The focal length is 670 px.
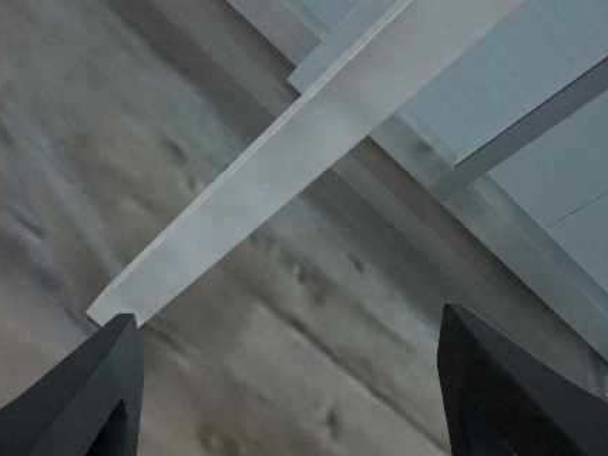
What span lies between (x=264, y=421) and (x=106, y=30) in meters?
0.48

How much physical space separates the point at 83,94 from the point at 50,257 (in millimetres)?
209

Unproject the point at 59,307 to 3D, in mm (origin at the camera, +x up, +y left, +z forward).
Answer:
(-66, 206, 556)

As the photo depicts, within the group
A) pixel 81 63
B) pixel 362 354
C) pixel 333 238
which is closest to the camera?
pixel 81 63

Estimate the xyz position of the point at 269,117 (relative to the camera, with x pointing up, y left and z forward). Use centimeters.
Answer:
(15.0, 4.6, 90.8)

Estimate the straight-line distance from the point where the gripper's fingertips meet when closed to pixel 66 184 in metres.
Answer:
0.56

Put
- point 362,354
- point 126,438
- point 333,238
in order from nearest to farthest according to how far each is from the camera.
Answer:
point 126,438 → point 362,354 → point 333,238

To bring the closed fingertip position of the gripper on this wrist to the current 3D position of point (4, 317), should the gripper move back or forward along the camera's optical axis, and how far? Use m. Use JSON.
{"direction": "forward", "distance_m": 0.402}

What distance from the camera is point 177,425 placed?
572 millimetres

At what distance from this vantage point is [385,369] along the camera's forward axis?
0.79 metres

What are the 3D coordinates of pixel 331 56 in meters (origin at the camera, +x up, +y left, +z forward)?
(0.237, -0.037, 0.925)

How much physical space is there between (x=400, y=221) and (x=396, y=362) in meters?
0.25

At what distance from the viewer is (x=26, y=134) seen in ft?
2.05

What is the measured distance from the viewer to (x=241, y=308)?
692 mm

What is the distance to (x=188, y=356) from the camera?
0.62 m

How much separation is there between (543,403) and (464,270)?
0.99m

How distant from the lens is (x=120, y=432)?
0.343ft

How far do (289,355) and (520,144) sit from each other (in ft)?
1.65

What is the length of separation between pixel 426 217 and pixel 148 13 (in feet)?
1.66

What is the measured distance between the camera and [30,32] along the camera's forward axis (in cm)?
69.7

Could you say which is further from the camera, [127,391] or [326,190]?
[326,190]

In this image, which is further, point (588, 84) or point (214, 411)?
point (588, 84)

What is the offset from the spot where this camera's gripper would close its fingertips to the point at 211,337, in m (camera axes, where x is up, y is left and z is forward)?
(-0.087, 0.087, 0.528)

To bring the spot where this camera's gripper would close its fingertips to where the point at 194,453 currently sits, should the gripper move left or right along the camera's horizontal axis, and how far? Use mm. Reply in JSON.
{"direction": "left", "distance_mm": 91}

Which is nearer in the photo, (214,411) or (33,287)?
(33,287)

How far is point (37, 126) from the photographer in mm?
639

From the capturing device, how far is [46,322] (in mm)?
541
